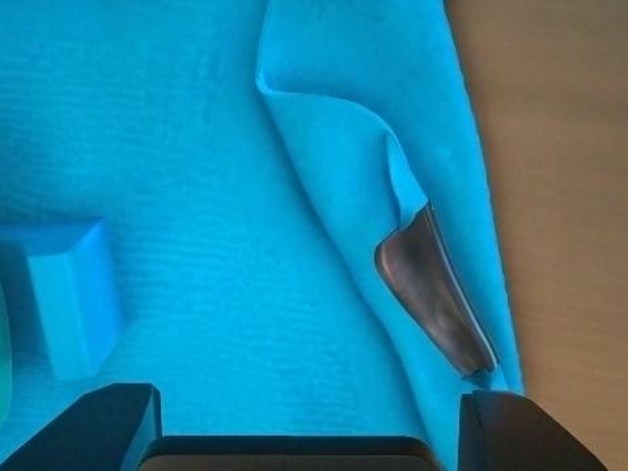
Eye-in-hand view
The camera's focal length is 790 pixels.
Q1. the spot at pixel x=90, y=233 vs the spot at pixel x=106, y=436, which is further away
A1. spot at pixel x=90, y=233

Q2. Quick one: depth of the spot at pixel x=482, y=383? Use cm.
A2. 19.2

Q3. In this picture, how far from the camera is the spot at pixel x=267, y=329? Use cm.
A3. 20.2

